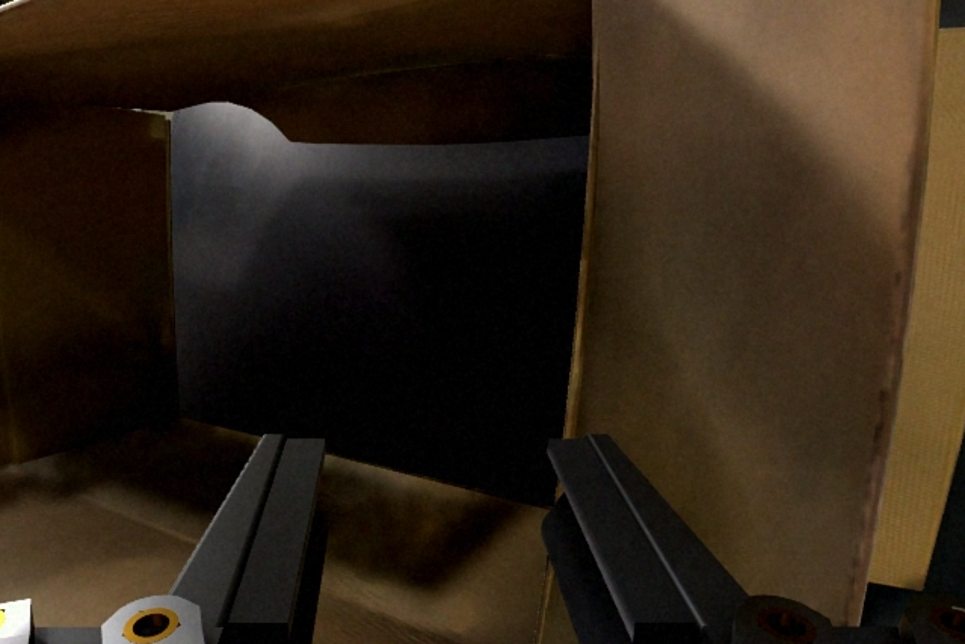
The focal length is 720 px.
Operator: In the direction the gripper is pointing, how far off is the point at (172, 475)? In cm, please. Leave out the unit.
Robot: 35.9
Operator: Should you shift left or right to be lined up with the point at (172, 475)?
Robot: left
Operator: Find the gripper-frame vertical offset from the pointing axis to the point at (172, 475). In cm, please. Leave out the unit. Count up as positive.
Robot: -19.0
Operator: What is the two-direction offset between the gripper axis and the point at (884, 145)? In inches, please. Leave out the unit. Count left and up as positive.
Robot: -3.3, 2.6
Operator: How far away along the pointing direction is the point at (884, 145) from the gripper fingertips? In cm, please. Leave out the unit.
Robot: 1.2
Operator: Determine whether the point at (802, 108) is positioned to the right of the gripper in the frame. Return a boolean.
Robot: true
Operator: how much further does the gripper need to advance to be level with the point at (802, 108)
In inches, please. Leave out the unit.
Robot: 1.6
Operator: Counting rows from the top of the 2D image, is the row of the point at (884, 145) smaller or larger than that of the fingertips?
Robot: smaller
